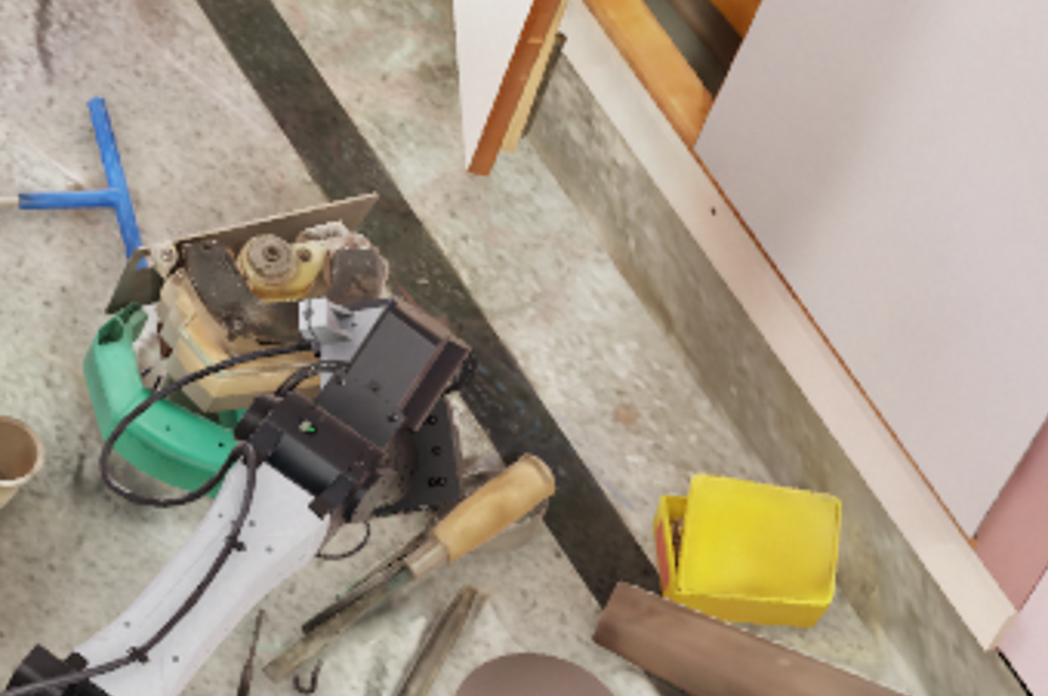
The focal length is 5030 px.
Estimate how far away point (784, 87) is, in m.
3.367
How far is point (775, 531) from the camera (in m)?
3.437
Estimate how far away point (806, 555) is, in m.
3.446
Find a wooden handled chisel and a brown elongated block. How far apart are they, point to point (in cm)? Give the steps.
Wooden handled chisel: pixel (507, 488), depth ≈ 341.0 cm
Brown elongated block: pixel (753, 669), depth ≈ 338.8 cm
Offset in the image plane ≈ 20.6 cm
Depth offset = 341.0 - 338.8 = 2.2 cm
Distance = sqrt(offset in the image plane^2 + depth offset^2) = sqrt(20.6^2 + 2.2^2) = 20.7 cm
